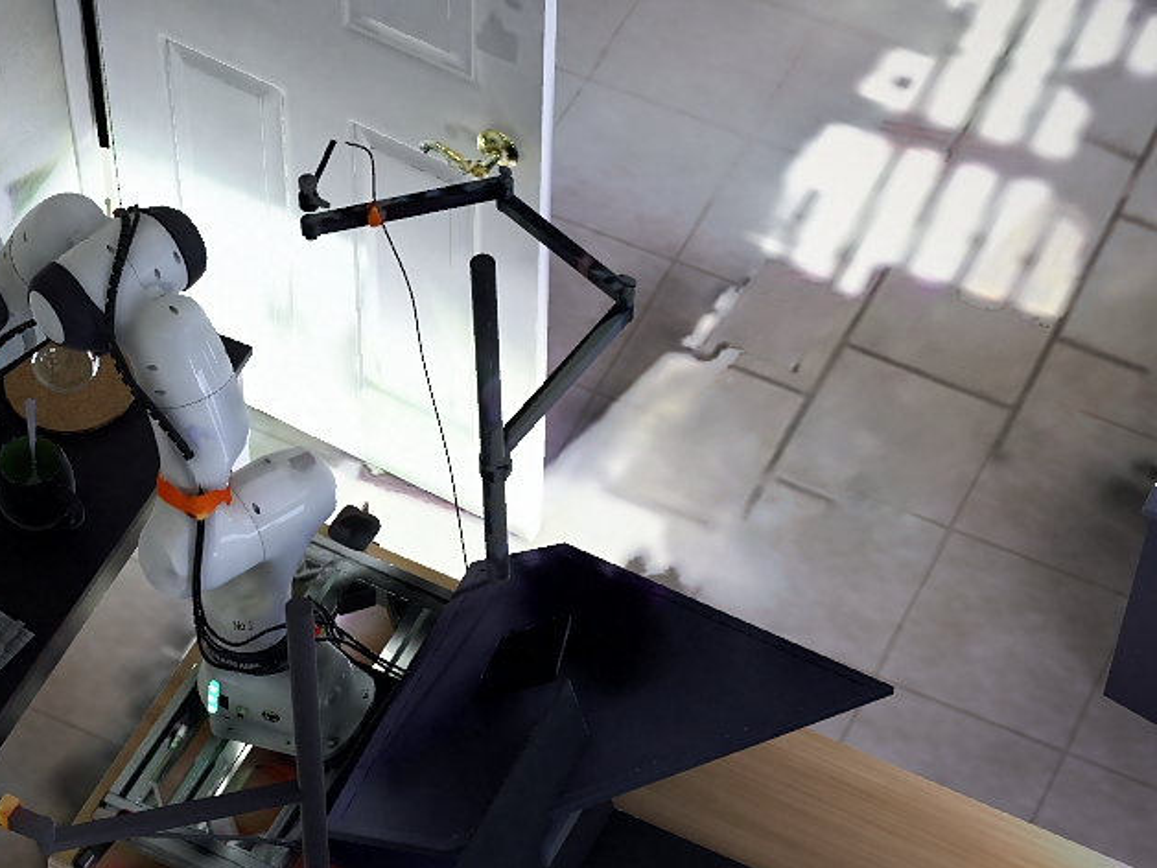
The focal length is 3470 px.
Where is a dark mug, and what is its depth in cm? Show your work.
Pixel: (8, 478)
Opposite edges: (19, 435), (47, 528)
Span in pixels = √((47 − 19)² + (528 − 435)²) = 97 px
Actual span ≈ 12.7 cm
Distance = focal length × actual span / span in pixels = 3470 × 12.7 / 97 = 454.3 cm
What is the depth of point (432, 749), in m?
4.202
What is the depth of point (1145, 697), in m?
5.220
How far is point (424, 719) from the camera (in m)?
4.227
